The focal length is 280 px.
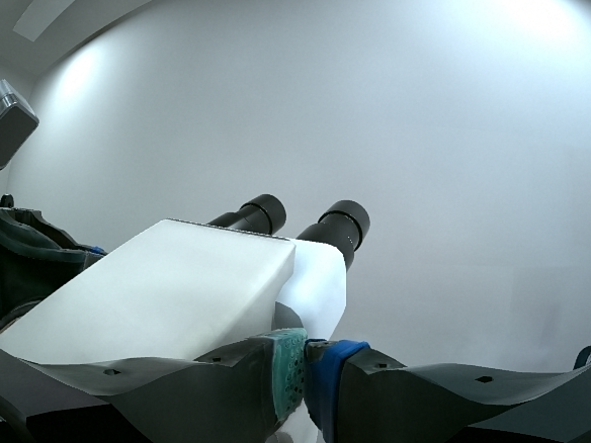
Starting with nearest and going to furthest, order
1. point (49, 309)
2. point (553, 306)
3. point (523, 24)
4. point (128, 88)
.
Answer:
point (49, 309) → point (553, 306) → point (523, 24) → point (128, 88)

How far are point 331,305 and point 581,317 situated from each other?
1.261m

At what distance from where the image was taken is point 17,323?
0.062 metres

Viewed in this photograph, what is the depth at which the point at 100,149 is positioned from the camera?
1.347 metres

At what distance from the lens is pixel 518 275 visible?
73.1cm

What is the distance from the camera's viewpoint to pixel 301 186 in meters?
0.976

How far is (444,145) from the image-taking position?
0.845 metres

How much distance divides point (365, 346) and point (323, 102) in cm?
104.4

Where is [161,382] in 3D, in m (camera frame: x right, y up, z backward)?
(-0.015, -0.019, -0.026)

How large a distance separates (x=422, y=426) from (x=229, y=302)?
2.26 inches

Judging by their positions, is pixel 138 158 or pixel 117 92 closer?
pixel 138 158

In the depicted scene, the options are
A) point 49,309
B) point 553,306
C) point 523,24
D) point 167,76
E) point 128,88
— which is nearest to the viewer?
point 49,309

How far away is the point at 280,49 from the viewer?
3.472 feet

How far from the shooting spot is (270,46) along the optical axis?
107.5 centimetres

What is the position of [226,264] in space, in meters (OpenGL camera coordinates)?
(-0.023, -0.014, -0.088)

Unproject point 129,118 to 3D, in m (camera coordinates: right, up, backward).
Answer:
(-0.940, 0.570, -1.292)

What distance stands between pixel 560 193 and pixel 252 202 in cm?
113.9

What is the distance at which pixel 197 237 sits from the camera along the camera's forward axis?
10.9 cm

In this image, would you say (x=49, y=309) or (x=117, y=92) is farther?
(x=117, y=92)

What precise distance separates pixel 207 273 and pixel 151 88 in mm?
1596

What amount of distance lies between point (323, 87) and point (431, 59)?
46.2cm

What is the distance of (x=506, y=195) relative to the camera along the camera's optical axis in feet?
2.517

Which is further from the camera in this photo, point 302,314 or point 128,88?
point 128,88
